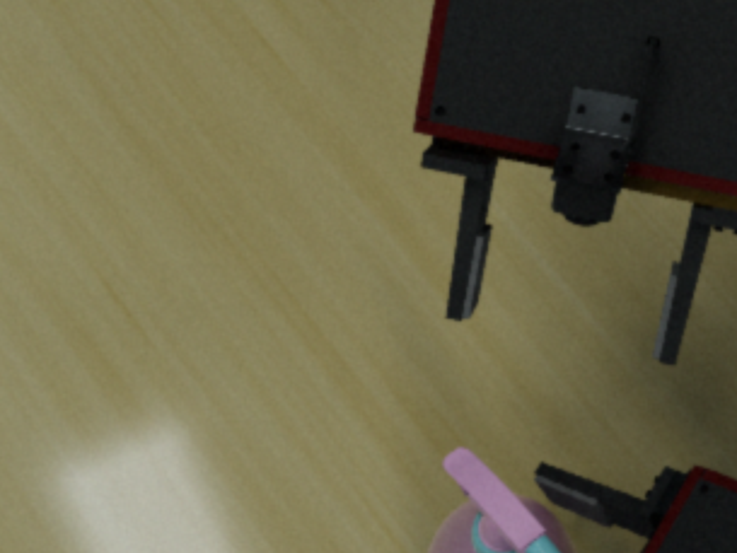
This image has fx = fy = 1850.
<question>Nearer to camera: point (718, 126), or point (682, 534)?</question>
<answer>point (718, 126)</answer>
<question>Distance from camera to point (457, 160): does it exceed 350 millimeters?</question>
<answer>yes</answer>
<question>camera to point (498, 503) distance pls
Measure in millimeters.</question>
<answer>roughly 802 millimeters</answer>
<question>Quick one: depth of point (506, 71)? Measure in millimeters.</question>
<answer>roughly 738 millimeters</answer>
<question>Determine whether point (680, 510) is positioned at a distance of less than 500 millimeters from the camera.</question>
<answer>no</answer>
